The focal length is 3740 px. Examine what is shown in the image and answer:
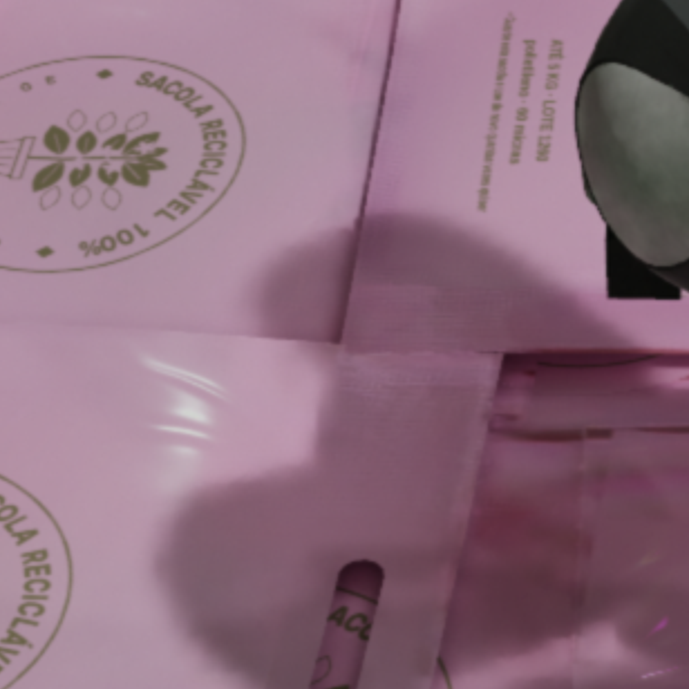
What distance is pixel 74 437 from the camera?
4.993 ft

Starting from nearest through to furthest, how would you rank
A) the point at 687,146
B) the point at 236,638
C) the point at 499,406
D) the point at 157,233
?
the point at 687,146 → the point at 236,638 → the point at 499,406 → the point at 157,233

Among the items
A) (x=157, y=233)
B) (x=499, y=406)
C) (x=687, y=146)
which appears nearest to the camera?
(x=687, y=146)

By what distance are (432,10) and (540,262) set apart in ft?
0.64

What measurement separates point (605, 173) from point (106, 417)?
17.88 inches

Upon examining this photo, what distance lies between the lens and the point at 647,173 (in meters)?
1.10

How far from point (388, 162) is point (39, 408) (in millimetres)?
210

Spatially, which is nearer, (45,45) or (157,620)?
(157,620)

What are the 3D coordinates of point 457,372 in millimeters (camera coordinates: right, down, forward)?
(46, 11, 1536)

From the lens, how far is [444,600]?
1440mm

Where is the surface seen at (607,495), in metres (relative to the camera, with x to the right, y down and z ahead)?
(0.104, 0.060, 1.485)

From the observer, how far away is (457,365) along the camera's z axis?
5.050ft

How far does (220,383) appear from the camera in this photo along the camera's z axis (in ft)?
5.05

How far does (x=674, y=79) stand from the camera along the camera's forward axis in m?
1.08

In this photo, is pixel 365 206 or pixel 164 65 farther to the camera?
pixel 164 65

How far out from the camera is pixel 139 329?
61.75 inches

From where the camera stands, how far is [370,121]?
1.68m

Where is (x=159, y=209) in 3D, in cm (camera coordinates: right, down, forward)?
(-8.1, -6.0, 165.0)

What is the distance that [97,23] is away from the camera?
5.780ft

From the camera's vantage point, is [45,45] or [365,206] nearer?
[365,206]

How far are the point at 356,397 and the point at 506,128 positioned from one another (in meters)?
0.18

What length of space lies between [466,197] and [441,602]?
0.793 ft

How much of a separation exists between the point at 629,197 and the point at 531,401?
0.43 meters
